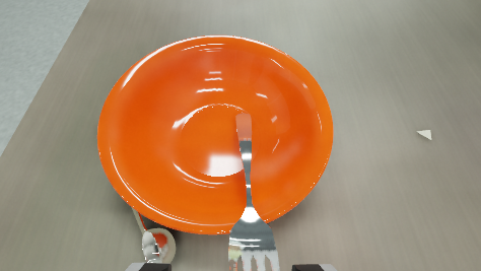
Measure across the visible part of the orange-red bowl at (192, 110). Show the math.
Actual size ≈ 16.8 cm
Edge pixels: (97, 134), (333, 134)
Size in pixels = 333 - 97 = 236 px
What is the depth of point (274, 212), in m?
0.119
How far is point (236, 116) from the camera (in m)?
0.197
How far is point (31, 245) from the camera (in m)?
0.162
